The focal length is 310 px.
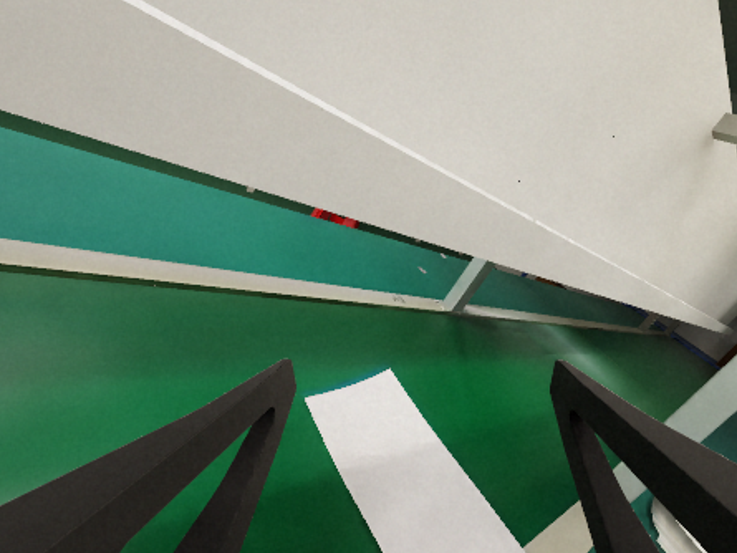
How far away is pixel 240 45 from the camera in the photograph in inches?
6.45

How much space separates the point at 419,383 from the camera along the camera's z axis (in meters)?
0.52

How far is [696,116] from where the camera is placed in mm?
340

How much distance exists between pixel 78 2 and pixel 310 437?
0.38m

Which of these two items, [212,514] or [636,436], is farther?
[212,514]

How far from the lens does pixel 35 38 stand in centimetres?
11.1

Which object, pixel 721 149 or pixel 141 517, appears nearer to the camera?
pixel 141 517

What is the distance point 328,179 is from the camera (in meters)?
0.17

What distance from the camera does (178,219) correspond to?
1.953ft

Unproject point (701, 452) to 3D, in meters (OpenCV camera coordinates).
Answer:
(0.063, 0.032, 0.052)

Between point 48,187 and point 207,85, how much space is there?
1.785 feet

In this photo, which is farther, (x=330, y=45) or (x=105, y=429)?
(x=105, y=429)

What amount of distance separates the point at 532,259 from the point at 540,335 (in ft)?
2.56

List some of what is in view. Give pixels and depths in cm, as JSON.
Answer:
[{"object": "long flat strip", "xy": [558, 548], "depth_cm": 38.4}, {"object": "long white sheet", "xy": [403, 452], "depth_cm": 40.6}]

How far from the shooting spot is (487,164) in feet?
0.88

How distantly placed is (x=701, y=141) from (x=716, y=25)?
197 millimetres

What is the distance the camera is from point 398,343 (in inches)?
23.02

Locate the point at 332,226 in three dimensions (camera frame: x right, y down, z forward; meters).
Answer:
(-0.078, -0.150, 0.886)
